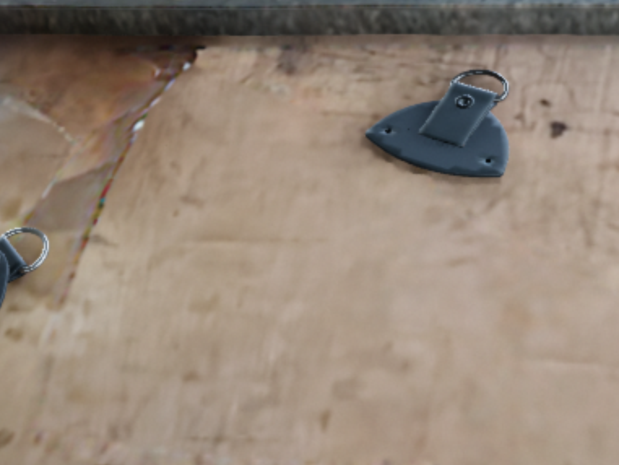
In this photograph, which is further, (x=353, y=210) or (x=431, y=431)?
(x=353, y=210)

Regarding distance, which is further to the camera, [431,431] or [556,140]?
[556,140]

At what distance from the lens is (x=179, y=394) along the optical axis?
50.8 centimetres

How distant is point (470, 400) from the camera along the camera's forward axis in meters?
0.49

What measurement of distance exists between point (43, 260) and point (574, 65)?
20.0cm

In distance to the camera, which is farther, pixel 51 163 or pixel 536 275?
pixel 51 163

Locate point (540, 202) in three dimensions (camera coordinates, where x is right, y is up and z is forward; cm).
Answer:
(7.6, 1.0, 54.6)

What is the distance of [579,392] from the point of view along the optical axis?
19.19 inches

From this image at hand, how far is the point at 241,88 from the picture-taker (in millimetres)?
610

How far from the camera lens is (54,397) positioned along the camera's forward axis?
0.51m

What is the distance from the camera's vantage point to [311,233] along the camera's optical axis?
0.55 m

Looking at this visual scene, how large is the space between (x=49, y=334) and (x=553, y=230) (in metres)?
0.17

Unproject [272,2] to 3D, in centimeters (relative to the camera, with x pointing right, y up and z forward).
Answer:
(-1.4, 8.6, 62.0)

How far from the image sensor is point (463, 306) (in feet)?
1.70

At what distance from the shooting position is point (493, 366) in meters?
0.50

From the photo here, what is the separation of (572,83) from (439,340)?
5.00 inches

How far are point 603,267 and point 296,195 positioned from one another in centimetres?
10.9

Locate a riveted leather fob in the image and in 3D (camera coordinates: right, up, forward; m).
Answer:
(450, 150), at (0.048, 0.028, 0.566)
